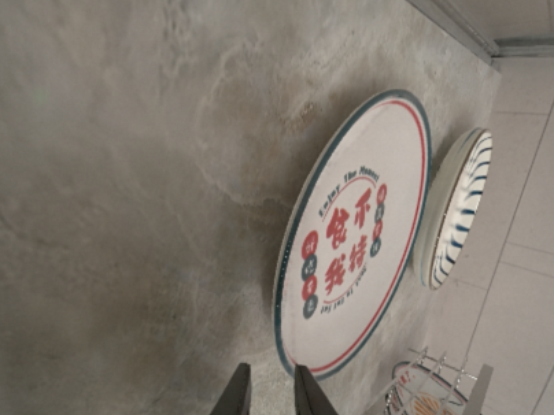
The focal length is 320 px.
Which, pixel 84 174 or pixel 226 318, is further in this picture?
pixel 226 318

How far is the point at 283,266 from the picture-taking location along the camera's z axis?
0.465ft

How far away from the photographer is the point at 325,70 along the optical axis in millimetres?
168

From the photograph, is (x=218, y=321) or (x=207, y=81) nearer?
(x=207, y=81)

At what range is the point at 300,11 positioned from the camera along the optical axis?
0.14 meters

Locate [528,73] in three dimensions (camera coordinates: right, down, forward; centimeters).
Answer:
(38.3, -20.4, 49.9)

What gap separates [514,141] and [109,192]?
61.8 cm

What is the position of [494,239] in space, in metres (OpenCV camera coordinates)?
(0.382, 0.057, 0.566)

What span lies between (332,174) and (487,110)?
0.43 m

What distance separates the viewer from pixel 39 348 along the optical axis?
97mm

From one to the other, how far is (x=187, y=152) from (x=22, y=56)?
53 mm

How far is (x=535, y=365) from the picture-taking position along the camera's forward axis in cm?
56.0

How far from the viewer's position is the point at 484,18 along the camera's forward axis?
42.1cm

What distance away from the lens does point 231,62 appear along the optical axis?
123mm

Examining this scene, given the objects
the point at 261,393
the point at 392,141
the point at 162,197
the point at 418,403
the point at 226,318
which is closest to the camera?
the point at 162,197

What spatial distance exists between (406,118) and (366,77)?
4.2 cm

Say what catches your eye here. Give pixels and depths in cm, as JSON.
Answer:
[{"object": "white patterned plate", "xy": [331, 312], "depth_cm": 24.1}]

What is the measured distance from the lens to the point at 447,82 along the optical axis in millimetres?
318
